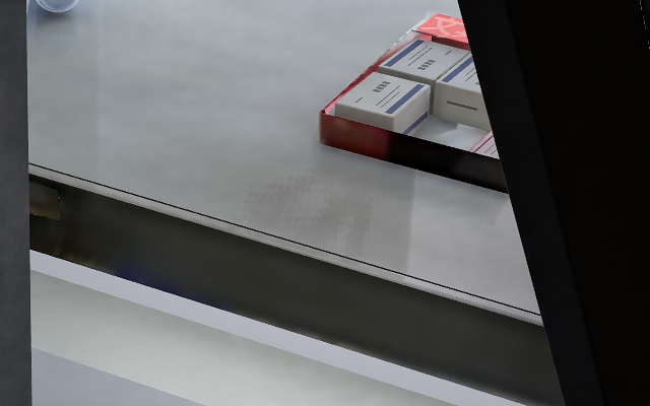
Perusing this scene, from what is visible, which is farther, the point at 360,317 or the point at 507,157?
the point at 360,317

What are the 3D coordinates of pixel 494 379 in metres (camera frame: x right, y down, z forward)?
(0.090, 0.094, 1.254)

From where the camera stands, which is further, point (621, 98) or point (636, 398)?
point (636, 398)

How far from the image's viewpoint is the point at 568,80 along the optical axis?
0.809m

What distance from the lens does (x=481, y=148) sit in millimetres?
1376

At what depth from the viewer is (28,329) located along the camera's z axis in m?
0.860

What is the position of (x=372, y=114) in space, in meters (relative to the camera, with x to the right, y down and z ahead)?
(0.028, -0.053, 1.387)

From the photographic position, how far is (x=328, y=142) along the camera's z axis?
140.2 cm

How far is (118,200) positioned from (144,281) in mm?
51

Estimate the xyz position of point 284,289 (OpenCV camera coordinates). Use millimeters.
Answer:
(-22, 48, 1299)

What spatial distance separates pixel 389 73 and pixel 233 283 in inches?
7.93

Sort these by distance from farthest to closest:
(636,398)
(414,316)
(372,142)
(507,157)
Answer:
(372,142), (414,316), (636,398), (507,157)

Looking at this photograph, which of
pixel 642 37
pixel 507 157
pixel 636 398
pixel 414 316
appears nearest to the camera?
pixel 642 37

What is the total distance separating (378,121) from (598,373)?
50.1cm

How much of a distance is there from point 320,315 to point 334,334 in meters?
0.013

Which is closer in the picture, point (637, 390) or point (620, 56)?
point (620, 56)

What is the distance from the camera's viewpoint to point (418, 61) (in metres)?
1.455

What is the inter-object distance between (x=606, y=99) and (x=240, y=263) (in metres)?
0.520

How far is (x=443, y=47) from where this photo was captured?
1477mm

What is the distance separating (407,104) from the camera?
4.590 ft

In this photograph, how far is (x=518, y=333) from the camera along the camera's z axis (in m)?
1.234

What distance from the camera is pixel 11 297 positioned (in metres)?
0.843

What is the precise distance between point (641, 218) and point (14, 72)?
9.07 inches
